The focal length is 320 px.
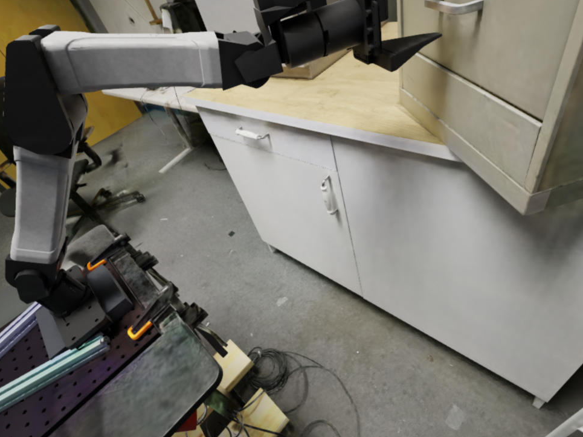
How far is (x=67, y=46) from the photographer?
335 millimetres

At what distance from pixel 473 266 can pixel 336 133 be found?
44.0cm

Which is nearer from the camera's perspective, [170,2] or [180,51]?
[180,51]

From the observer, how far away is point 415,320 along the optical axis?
108.3 centimetres

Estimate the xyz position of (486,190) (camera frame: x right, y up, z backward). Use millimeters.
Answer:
(358, 52, -571)

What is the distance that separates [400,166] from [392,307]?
646 mm

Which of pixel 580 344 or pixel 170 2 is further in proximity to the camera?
pixel 170 2

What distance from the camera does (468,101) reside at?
0.437 metres

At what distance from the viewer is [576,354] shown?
2.255 ft

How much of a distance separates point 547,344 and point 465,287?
0.207 metres

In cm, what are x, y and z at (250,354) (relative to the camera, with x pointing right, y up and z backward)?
(-16.9, -56.6, -133.0)

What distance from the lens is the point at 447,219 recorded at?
0.682m

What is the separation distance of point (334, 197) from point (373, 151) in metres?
0.244

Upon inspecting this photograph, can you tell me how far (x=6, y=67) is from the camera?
0.321 metres

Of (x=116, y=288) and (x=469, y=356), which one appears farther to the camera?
(x=469, y=356)

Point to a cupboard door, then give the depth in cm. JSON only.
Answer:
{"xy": [272, 192], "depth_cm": 117.5}

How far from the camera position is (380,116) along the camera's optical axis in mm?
664

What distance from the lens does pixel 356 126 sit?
26.06 inches
